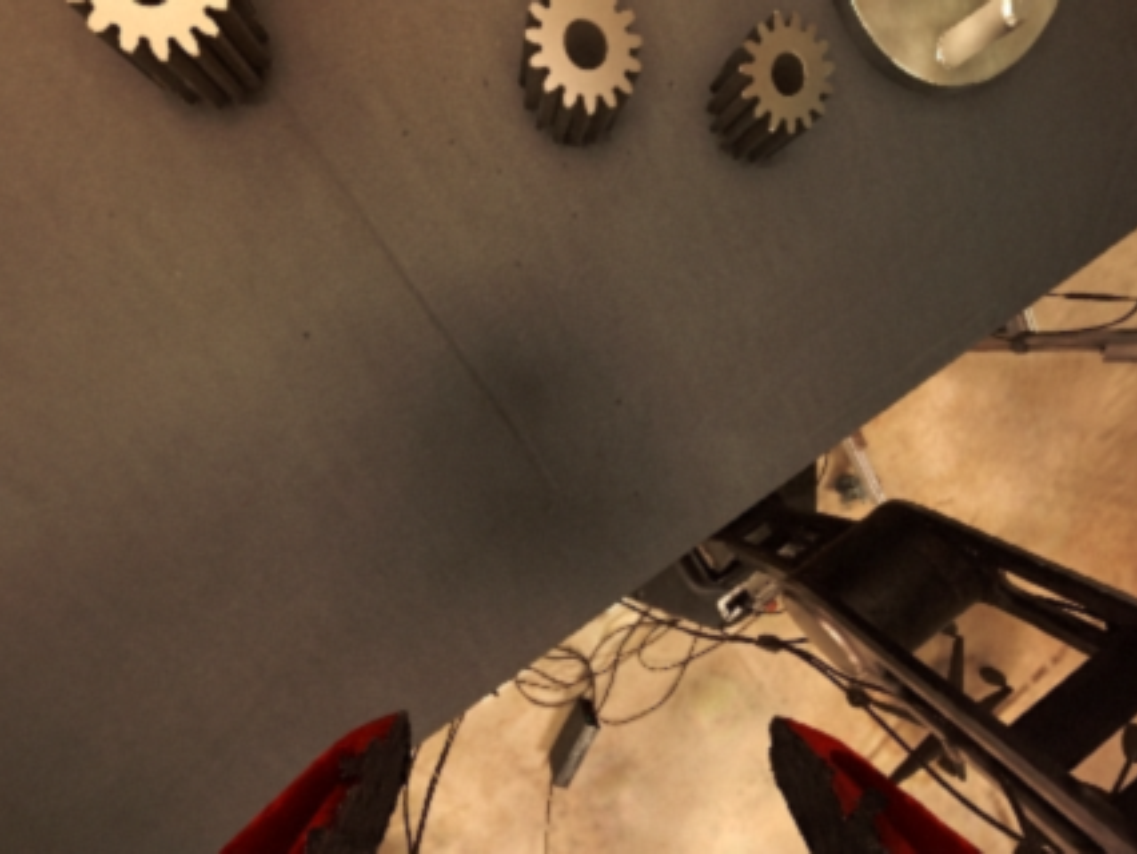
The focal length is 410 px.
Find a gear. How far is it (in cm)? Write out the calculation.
Location: (786, 89)
Edge pixels: (731, 56), (812, 122)
Size in the image = √((812 - 731)² + (122 - 56)²) = 104 px
Physical size ≈ 4.1 cm
Depth = focal length × physical size / size in the image = 410 × 4.1 / 104 = 16.2 cm
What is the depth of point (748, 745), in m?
1.437
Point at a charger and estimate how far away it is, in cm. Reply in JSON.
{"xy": [561, 764], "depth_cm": 118.2}
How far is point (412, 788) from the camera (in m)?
1.188
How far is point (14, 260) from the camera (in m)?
0.138
